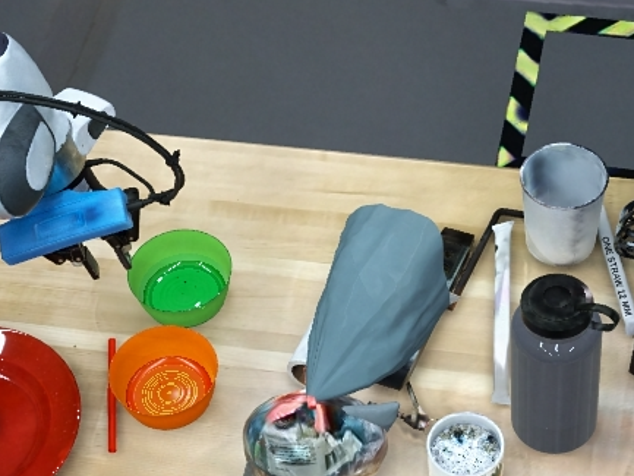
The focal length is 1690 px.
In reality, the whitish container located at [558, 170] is 0.09 m wide.
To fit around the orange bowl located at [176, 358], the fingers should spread 0.12 m.
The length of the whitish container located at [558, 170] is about 0.14 m.
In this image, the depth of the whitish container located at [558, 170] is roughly 1.93 m.
